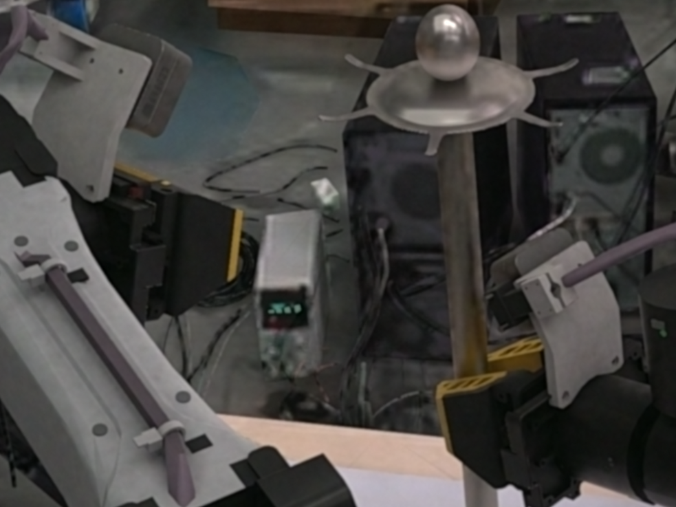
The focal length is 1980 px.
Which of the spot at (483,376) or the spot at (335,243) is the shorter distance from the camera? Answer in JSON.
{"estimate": "spot at (483,376)"}
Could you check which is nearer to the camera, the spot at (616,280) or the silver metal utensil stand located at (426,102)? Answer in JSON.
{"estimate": "silver metal utensil stand located at (426,102)"}
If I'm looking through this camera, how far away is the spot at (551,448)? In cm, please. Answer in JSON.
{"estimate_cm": 101}
